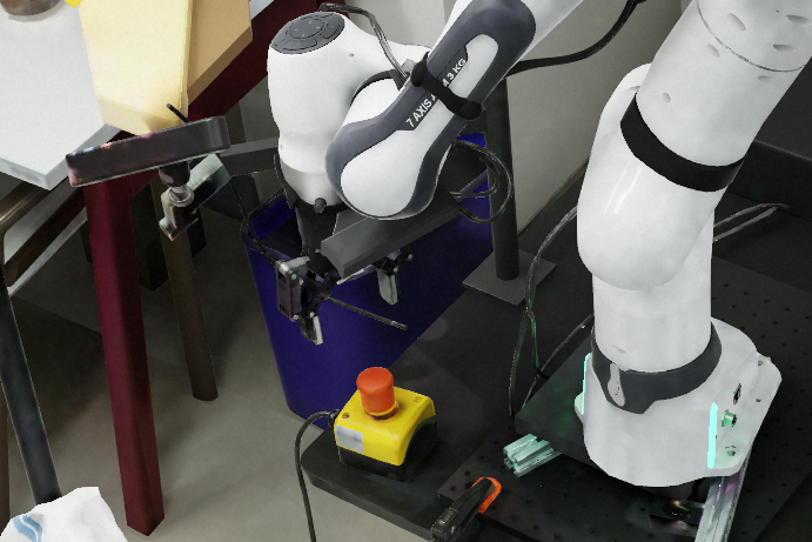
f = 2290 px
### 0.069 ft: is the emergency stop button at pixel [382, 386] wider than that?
yes

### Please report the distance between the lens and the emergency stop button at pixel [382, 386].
7.5 ft

